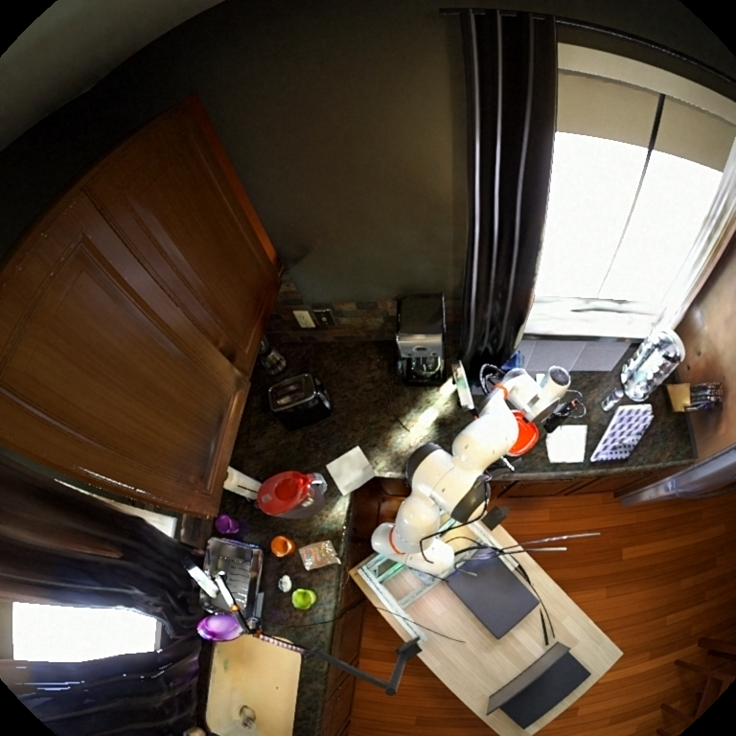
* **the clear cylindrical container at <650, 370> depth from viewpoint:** 103.6 centimetres
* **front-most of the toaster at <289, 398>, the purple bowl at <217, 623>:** the purple bowl
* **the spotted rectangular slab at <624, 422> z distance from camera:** 113.0 centimetres
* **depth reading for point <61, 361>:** 39.2 centimetres
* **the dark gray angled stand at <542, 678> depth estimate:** 76.3 centimetres
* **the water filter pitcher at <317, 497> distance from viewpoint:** 115.0 centimetres
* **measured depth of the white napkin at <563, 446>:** 117.6 centimetres
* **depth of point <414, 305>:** 122.4 centimetres
